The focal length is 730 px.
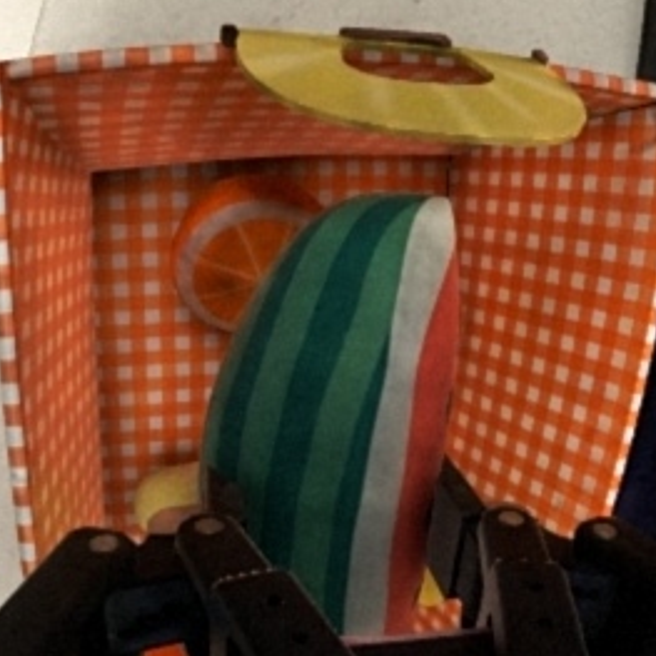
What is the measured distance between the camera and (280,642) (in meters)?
0.087

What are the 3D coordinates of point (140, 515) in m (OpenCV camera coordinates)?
(-0.066, 0.066, 0.246)

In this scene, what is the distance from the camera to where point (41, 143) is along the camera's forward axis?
16.8cm

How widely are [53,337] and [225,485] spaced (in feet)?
0.243

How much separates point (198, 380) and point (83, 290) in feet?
0.193

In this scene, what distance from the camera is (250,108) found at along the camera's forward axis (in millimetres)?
189

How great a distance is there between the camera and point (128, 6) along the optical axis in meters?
0.225

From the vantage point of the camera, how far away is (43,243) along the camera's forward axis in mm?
174

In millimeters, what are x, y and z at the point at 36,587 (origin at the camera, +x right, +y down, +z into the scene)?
(-44, 39, 98)

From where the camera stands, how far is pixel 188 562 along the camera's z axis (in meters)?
0.114

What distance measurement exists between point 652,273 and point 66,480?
18.2cm

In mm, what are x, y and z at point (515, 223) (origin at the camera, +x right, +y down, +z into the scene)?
(66, -37, 248)

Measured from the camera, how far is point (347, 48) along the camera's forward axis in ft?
0.511

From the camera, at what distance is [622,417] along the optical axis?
0.696ft

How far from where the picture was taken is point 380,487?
13.8cm

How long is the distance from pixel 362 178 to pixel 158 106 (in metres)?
0.106

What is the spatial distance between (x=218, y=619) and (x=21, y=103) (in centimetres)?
11.7
